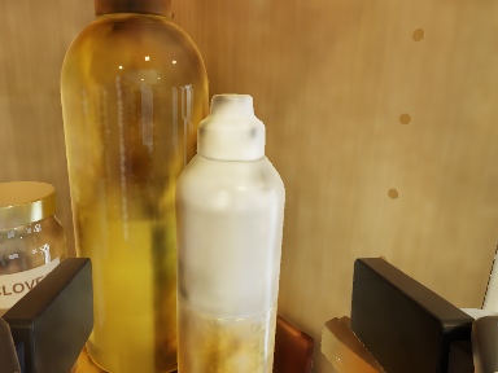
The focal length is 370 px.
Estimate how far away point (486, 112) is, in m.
0.126
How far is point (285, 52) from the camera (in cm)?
19.9
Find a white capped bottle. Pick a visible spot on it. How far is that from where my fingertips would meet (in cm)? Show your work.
Where the fingertips would meet: at (221, 280), depth ≈ 11.2 cm
White capped bottle: at (243, 200), depth ≈ 16.7 cm
Forward = object depth − fingertip depth = 16.7 − 11.2 = 5.5 cm
Right of the fingertips ≈ 1.3 cm
Down from the fingertips ≈ -2.3 cm
Total distance = √(forward² + right² + down²) = √(5.5² + 1.3² + (-2.3)²) = 6.1 cm
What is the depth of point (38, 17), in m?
0.285
